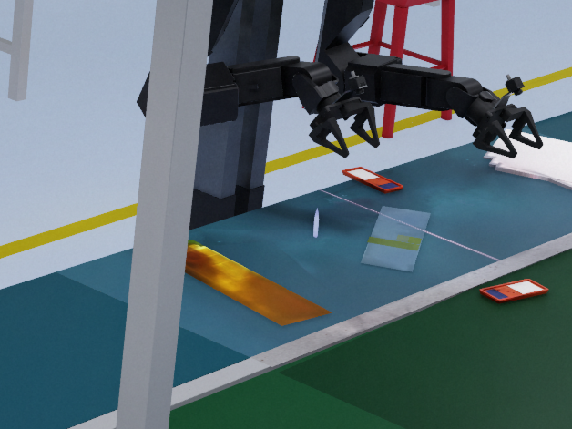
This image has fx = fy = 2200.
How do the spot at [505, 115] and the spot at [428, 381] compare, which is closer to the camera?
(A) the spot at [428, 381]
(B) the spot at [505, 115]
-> (A)
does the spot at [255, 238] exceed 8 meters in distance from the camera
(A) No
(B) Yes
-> (A)
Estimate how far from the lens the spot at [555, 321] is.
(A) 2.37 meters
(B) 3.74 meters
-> (B)
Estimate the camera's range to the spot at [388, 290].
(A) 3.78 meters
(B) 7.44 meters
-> (A)
